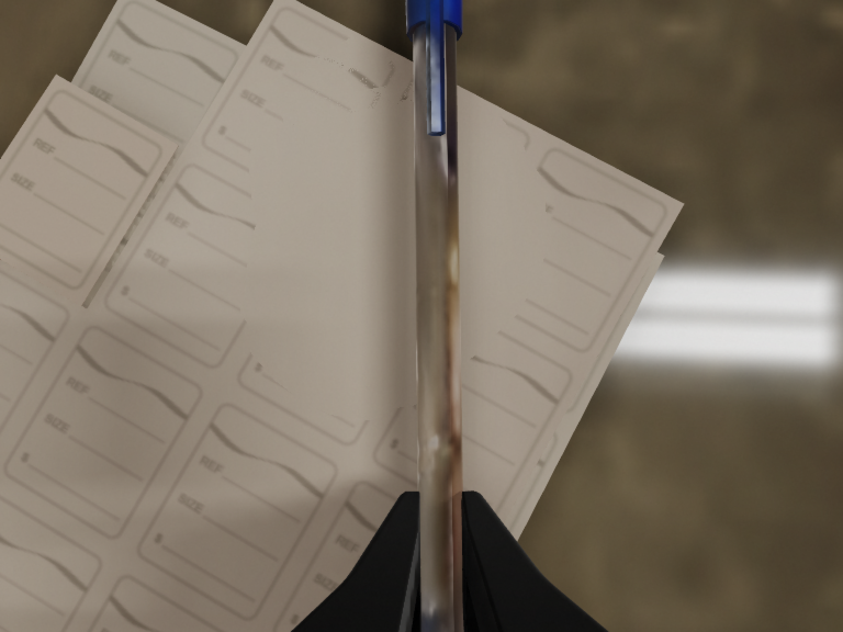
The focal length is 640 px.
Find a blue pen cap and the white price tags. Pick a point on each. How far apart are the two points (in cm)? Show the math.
Blue pen cap: at (434, 74), depth ≈ 11.0 cm
White price tags: at (51, 195), depth ≈ 13.7 cm
Difference across the image ≈ 8.3 cm
Depth difference = 13.7 - 11.0 = 2.7 cm
Straight-line distance = √(difference across the image² + depth difference²) = √(8.3² + 2.7²) = 8.7 cm
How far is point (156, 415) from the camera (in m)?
0.134
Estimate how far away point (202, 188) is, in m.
0.138
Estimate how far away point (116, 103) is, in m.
0.140
